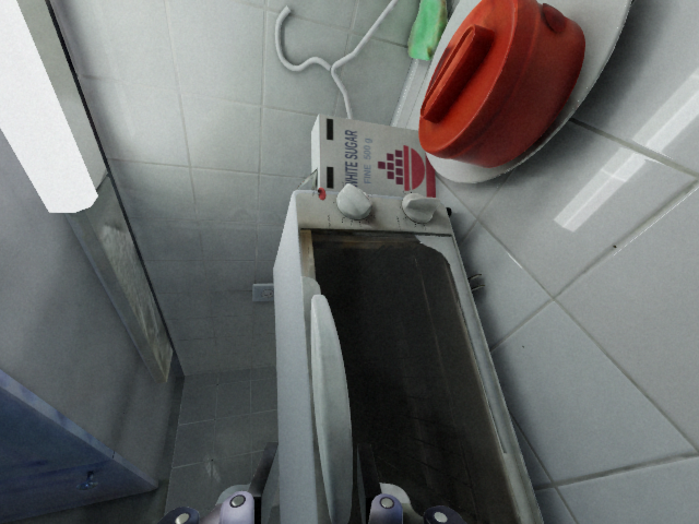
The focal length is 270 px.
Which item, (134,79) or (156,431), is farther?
(156,431)

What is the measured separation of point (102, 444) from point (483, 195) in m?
0.691

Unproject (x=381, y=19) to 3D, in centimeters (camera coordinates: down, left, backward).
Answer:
(-29.2, -3.6, -33.0)

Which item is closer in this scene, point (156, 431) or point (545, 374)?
point (545, 374)

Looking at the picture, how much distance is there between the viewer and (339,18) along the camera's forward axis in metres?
0.360

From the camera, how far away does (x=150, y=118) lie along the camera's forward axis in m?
0.375

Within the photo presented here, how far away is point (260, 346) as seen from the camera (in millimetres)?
910

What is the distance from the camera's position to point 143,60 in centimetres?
33.0

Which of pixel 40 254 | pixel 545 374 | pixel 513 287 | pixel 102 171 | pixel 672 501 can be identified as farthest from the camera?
pixel 102 171

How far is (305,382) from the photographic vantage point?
0.680ft

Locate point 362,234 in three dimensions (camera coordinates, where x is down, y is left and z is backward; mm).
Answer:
(-29, -11, -278)

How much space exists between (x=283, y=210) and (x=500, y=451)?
48.5 centimetres

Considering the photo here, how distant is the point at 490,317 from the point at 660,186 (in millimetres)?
163

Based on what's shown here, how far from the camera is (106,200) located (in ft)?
1.286

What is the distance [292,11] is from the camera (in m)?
0.341

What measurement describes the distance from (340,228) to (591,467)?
271 millimetres

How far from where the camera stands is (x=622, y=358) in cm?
20.3

